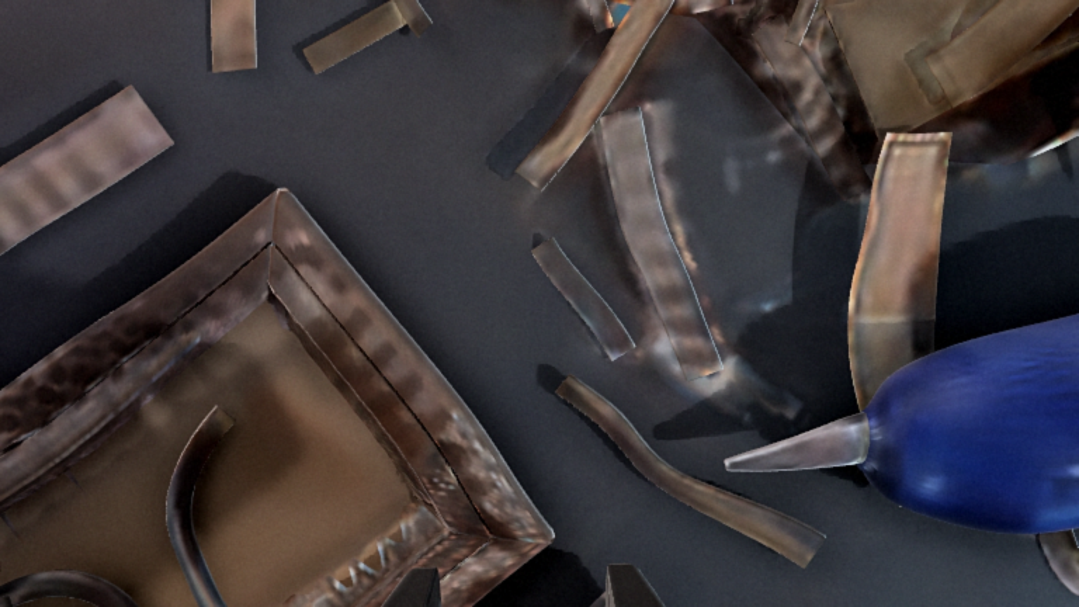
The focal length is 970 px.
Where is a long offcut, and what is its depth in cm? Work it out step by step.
Pixel: (793, 538)
Endpoints: (557, 394), (813, 556)
Size in pixels = √((813 − 557)² + (556 − 394)²) = 303 px
True size ≈ 4.7 cm
Depth = focal length × true size ÷ size in pixels = 970 × 4.7 ÷ 303 = 15.0 cm
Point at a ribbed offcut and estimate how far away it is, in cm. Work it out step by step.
Pixel: (37, 198)
Endpoints: (48, 137), (88, 200)
Size in pixels = √((88 − 48)² + (200 − 137)²) = 75 px
True size ≈ 1.1 cm
Depth = focal length × true size ÷ size in pixels = 970 × 1.1 ÷ 75 = 14.2 cm
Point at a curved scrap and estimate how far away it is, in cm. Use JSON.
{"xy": [25, 588], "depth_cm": 14.6}
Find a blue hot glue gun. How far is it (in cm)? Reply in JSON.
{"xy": [1001, 453], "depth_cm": 13.3}
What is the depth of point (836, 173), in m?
0.157
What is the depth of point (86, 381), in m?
0.145
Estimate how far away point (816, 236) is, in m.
0.157
